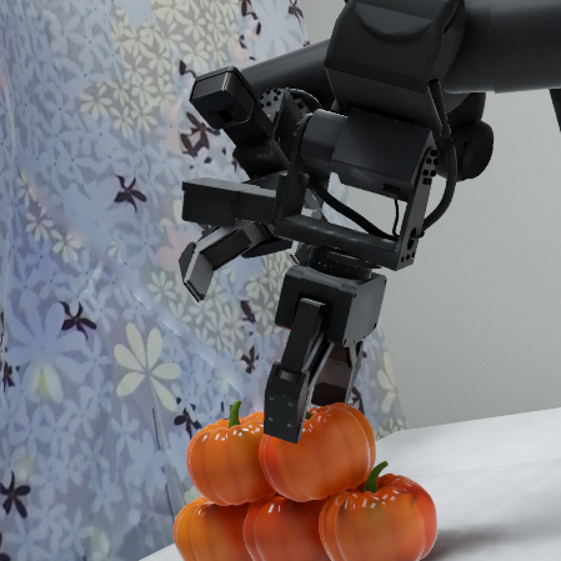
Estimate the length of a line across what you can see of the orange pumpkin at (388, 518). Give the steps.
Physical size ≈ 8.5 cm
Edges: (329, 557), (428, 493)
Apparent size = sqrt((428 - 329)^2 + (557 - 493)^2) = 118 px
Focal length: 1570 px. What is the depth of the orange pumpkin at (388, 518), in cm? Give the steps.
Distance = focal length * physical size / apparent size = 1570 * 8.5 / 118 = 113.1 cm
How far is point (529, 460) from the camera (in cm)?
140.2
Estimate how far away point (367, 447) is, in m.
1.154
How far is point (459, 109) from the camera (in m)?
1.741
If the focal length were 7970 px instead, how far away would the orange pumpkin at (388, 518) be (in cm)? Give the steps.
Distance = focal length * physical size / apparent size = 7970 * 8.5 / 118 = 574.1 cm
